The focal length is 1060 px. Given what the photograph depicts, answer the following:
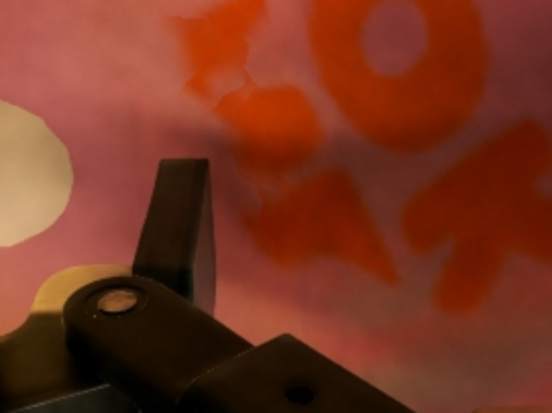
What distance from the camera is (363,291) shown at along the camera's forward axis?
154mm

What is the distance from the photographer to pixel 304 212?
0.502 ft

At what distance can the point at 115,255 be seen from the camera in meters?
0.188

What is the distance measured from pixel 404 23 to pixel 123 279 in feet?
0.185

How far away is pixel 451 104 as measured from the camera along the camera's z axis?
14.7 centimetres

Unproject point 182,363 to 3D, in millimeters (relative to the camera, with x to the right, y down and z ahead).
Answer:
(-9, 15, 104)

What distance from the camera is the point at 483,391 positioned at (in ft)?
0.505

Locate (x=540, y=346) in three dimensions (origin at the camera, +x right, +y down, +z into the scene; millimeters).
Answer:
(38, 20, 151)

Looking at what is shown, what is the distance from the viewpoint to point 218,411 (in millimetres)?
93

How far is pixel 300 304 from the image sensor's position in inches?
6.32

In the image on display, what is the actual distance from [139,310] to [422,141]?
5.3 cm

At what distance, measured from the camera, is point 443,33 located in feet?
0.484

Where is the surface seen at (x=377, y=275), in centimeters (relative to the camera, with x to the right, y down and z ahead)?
(1.5, 1.0, 15.3)

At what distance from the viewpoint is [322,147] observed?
149 mm
